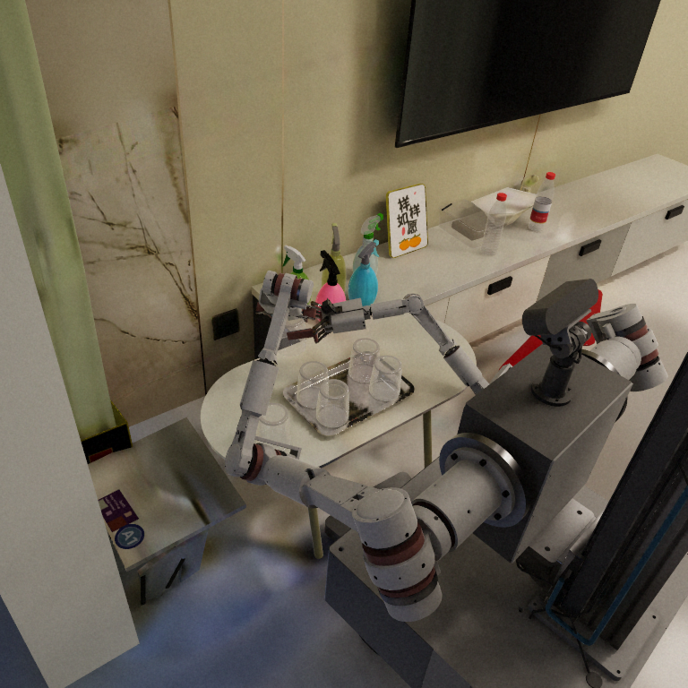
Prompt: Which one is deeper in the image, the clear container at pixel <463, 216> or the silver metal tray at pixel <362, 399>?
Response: the clear container

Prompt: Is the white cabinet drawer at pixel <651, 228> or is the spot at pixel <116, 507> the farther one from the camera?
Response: the white cabinet drawer at pixel <651, 228>

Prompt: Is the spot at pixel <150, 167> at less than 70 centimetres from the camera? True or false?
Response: false

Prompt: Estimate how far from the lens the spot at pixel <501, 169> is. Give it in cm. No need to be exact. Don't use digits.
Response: two hundred forty-seven centimetres

